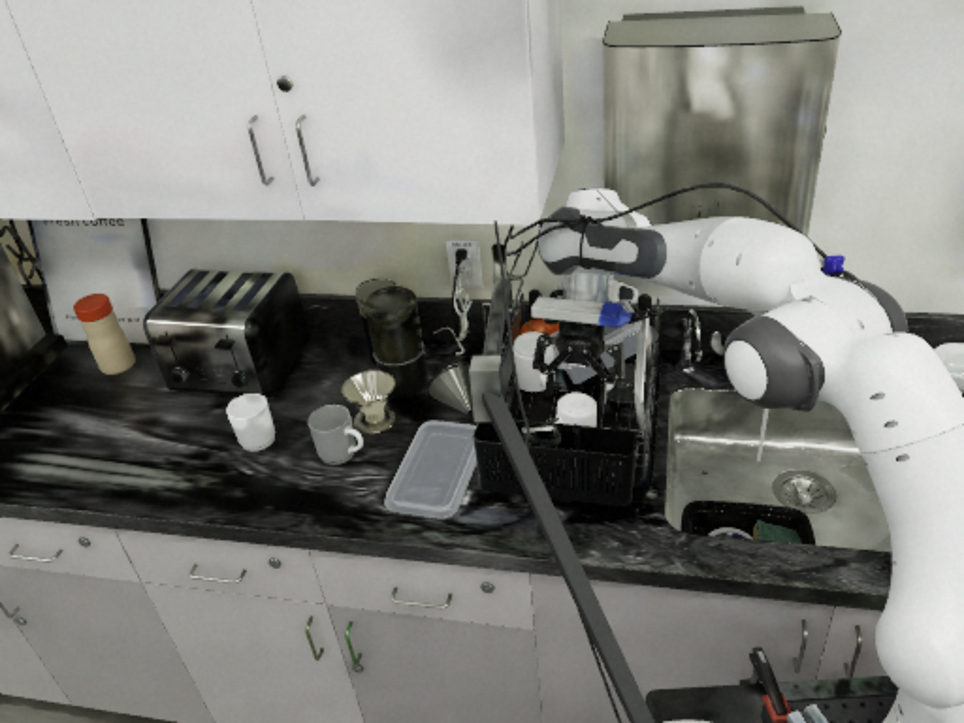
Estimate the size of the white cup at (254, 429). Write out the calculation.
Real size ≈ 11.4 cm
Endpoints: (243, 395), (261, 449)
Apparent size = √((261 - 243)² + (449 - 395)²) = 57 px
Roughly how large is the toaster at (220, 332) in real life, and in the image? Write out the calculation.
Real size ≈ 35.9 cm
Endpoints: (143, 330), (310, 335)
Apparent size = √((310 - 143)² + (335 - 330)²) = 167 px
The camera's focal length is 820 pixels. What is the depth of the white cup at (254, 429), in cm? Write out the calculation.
Depth = focal length · real size / apparent size = 820 · 11.4 / 57 = 164.0 cm
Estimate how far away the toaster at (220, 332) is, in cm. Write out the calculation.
Depth = focal length · real size / apparent size = 820 · 35.9 / 167 = 176.3 cm
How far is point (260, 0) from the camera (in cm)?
116.6
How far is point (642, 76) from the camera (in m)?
1.248
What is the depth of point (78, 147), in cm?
137.8
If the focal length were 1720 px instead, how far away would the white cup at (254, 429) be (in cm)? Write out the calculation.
Depth = focal length · real size / apparent size = 1720 · 11.4 / 57 = 344.0 cm
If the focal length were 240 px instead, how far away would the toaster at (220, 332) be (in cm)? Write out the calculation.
Depth = focal length · real size / apparent size = 240 · 35.9 / 167 = 51.6 cm
